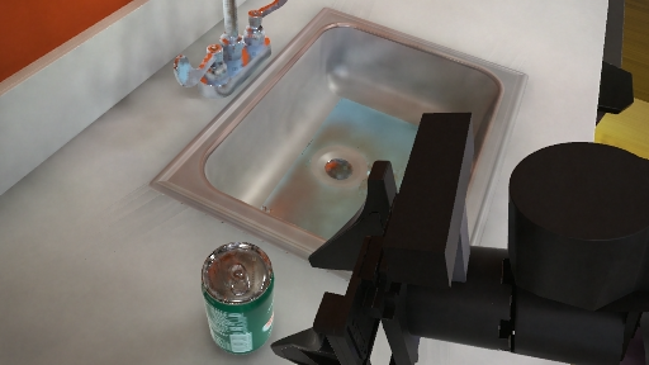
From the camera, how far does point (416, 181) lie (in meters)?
0.209

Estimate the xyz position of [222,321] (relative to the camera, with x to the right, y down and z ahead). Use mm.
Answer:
(-79, 108, 358)

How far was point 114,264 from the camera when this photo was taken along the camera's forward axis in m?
0.462

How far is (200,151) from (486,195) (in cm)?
35.5

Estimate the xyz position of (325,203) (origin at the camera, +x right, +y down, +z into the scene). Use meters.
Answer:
(0.001, 0.031, 0.684)

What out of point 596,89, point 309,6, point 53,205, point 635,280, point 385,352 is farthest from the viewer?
point 309,6

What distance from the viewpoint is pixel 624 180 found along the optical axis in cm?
18.6

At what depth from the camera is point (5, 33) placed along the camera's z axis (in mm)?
454

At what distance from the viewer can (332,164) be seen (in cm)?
74.7

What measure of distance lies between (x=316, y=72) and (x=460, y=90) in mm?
251

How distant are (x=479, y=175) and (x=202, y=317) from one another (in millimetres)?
375

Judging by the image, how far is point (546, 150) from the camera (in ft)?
0.685

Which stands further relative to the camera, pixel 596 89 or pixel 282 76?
pixel 596 89

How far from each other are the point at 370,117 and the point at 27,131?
51.8cm

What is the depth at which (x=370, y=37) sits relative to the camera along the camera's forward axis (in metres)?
0.794

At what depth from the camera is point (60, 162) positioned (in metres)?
0.538

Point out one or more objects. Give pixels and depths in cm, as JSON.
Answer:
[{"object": "faucet handle", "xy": [186, 79], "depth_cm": 53.7}, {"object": "green can", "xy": [244, 266], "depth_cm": 35.7}, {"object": "faucet spout", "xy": [231, 24], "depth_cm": 62.1}]

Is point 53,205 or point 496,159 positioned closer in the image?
point 53,205
